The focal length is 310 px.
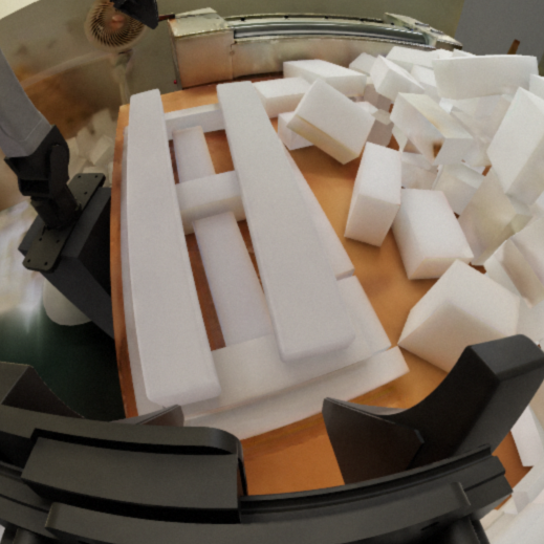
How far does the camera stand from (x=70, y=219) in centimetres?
38.9

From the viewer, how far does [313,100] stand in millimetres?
406

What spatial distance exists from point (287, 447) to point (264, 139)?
36.0 centimetres

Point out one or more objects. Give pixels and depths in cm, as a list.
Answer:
- long white foam bar [308, 314]: 25.2 cm
- loose foam block [524, 262]: 22.5 cm

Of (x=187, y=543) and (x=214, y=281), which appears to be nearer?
(x=187, y=543)

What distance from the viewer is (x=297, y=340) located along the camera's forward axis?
0.789 feet

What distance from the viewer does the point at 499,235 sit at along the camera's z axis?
319mm

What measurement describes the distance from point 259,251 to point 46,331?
1.11 meters

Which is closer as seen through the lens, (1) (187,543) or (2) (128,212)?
(1) (187,543)

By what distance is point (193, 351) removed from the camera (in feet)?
0.70

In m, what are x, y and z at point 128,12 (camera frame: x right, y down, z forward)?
(-0.221, -0.411, 0.324)

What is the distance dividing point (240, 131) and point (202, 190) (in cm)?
10.1

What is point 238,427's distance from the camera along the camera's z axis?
25.0cm

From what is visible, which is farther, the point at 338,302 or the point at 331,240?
the point at 331,240

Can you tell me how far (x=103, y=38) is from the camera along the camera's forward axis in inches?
31.70

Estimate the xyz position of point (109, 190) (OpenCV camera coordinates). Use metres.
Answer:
(-0.263, -0.134, 0.440)

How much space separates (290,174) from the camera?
1.120ft

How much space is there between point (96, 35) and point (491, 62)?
1.24 metres
